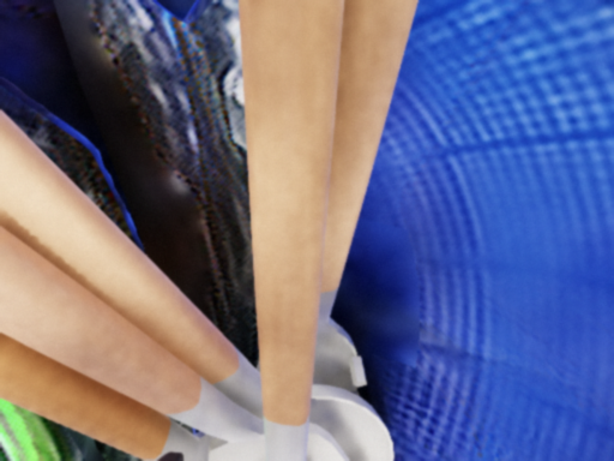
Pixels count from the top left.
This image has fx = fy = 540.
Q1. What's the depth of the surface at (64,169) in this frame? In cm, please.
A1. 16.8 centimetres

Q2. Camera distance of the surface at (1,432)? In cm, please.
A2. 17.4 centimetres

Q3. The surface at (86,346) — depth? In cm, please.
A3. 11.3 centimetres

